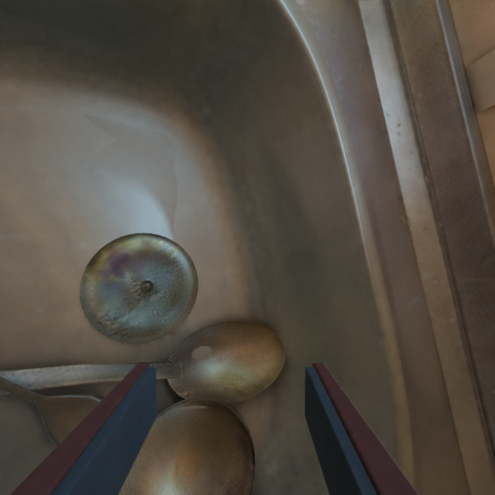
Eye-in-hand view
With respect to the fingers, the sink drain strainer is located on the left.
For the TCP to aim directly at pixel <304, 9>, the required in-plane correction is 4 centimeters right and 20 centimeters up.
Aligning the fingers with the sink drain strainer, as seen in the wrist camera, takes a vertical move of 3 centimeters up.
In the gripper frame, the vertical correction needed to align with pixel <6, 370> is 2 centimeters down.
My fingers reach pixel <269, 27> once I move 2 centimeters right, 19 centimeters up and 7 centimeters forward.
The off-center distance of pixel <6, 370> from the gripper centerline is 14 centimeters left.
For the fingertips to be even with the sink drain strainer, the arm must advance 10 centimeters.
